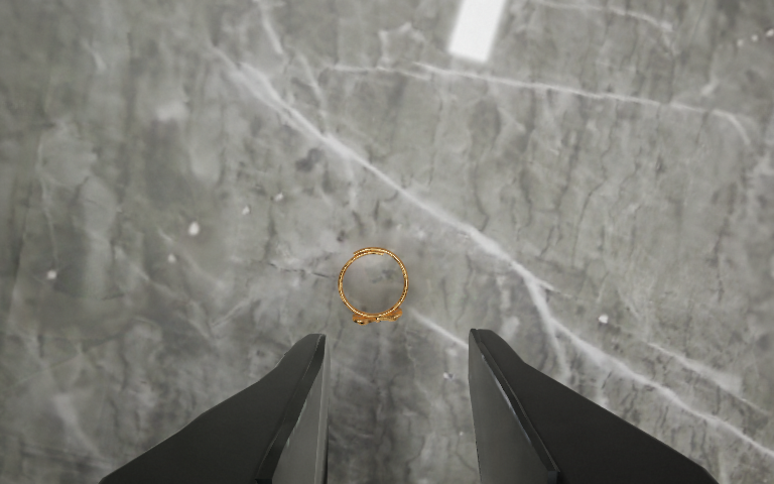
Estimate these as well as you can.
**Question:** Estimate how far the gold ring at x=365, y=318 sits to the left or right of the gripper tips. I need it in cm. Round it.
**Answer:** left: 1 centimetre

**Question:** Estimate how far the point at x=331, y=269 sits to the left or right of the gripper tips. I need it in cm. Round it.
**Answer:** left: 2 centimetres

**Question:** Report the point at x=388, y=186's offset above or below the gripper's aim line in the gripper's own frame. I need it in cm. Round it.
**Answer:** up: 4 centimetres

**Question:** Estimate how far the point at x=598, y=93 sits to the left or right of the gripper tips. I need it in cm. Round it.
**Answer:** right: 6 centimetres

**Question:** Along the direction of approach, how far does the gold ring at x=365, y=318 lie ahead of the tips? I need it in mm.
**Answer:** approx. 60 millimetres

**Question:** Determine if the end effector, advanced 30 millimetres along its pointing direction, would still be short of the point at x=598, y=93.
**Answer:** yep

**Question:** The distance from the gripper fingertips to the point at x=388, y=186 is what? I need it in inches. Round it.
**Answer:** approx. 3 inches

